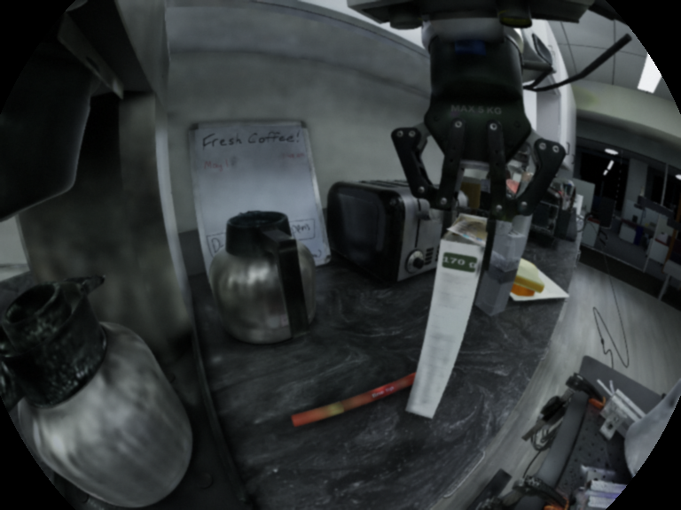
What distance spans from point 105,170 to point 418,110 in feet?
2.96

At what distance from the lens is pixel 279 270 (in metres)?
0.27

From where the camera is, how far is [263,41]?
14.70 inches

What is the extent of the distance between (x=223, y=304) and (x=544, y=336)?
1.708 ft

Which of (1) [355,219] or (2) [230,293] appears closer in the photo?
(2) [230,293]

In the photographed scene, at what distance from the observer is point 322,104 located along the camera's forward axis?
57.9 cm

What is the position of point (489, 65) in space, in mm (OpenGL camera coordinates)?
(95, 122, -111)

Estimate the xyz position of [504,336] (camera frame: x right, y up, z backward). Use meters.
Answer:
(0.272, -0.134, -0.345)

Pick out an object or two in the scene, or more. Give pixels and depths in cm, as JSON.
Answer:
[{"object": "silver coffee pot", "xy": [257, 260], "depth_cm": 30.9}, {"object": "white cardboard box", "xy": [441, 352], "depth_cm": 16.3}, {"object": "red marker", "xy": [372, 394], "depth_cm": 25.1}]

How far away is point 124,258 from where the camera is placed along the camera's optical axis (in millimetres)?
199

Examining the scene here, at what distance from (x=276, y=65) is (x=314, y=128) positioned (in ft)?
0.64

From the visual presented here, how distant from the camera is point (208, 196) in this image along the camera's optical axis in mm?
447

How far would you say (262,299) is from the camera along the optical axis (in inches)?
11.92

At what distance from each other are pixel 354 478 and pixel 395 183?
0.57 meters

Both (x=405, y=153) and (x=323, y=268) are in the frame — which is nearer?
(x=405, y=153)

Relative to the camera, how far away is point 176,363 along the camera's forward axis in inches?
10.47

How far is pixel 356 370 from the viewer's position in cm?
30.1

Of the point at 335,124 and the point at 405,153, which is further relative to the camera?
the point at 335,124
